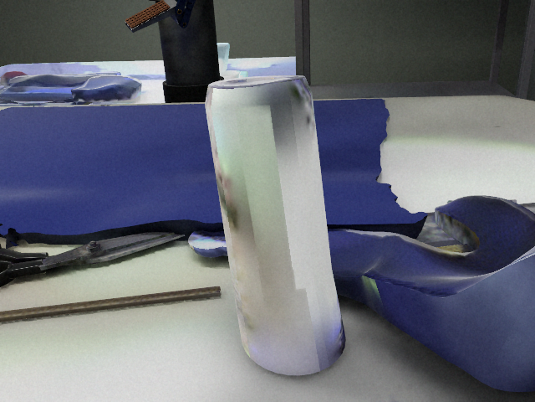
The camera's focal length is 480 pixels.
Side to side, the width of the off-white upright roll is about 6.2 centimetres.
